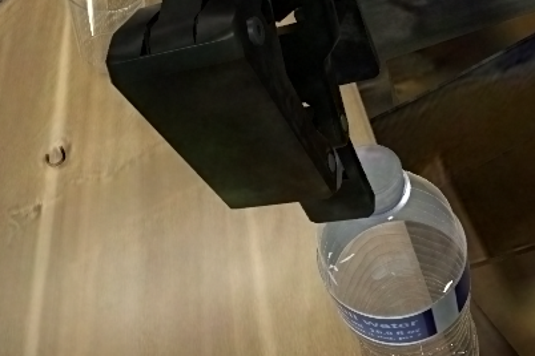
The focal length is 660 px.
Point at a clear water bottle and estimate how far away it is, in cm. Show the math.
Pixel: (411, 328)
Endpoints: (348, 325), (469, 265)
Apparent span = sqrt((469 - 348)^2 + (325 - 265)^2) = 135 px
True span: about 6.2 cm
Depth = focal length * true span / apparent span = 660 * 6.2 / 135 = 30.3 cm
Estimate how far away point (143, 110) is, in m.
0.128
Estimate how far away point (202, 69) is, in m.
0.117
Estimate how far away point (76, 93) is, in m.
0.655
